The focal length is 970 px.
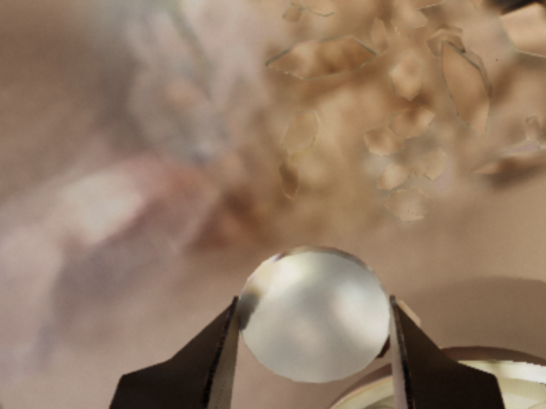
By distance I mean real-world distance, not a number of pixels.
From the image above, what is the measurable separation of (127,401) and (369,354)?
51 mm

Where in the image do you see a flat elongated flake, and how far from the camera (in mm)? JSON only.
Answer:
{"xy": [470, 79], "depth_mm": 289}

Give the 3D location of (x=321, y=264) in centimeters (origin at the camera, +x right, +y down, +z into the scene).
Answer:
(0.8, 0.9, 15.2)

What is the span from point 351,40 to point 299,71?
18 millimetres

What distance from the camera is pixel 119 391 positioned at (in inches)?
4.74

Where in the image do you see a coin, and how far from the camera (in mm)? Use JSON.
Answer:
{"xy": [315, 335], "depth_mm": 157}

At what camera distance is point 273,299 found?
154mm

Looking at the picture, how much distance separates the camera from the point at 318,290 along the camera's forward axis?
0.503ft

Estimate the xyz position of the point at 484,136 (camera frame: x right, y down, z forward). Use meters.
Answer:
(0.065, -0.021, 0.296)

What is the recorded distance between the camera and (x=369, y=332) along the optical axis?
0.511 feet

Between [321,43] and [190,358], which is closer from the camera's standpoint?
[190,358]

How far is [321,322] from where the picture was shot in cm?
15.6

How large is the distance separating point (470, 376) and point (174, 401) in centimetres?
3.7

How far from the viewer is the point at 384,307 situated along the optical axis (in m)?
0.154

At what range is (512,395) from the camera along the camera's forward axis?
318 millimetres

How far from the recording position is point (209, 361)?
12.8 centimetres

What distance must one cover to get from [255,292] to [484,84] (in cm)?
15.9

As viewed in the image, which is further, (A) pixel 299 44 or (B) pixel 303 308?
(A) pixel 299 44

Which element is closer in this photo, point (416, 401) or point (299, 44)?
point (416, 401)
